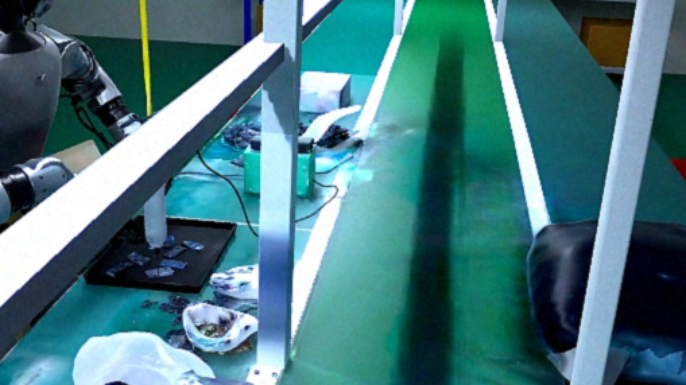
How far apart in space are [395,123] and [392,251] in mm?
783

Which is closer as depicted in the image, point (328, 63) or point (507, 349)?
point (507, 349)

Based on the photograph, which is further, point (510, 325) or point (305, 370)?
point (510, 325)

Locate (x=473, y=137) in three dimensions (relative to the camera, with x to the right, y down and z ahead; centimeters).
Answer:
(33.7, -14.1, 203.0)

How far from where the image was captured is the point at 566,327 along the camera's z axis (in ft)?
3.58

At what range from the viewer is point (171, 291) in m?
1.23

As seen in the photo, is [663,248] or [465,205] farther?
[465,205]

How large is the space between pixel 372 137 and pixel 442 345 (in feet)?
3.11

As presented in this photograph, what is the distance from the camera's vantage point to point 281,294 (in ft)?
3.30

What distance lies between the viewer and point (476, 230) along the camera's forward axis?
1.50 metres

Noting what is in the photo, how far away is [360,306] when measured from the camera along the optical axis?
1219 millimetres

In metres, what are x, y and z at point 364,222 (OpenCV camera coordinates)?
(0.041, 0.058, 1.512)

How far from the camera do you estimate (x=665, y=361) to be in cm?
102.1

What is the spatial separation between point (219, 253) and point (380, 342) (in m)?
0.35

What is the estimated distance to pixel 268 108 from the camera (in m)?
0.92

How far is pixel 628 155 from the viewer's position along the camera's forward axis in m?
0.89

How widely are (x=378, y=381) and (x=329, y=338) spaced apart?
0.12m
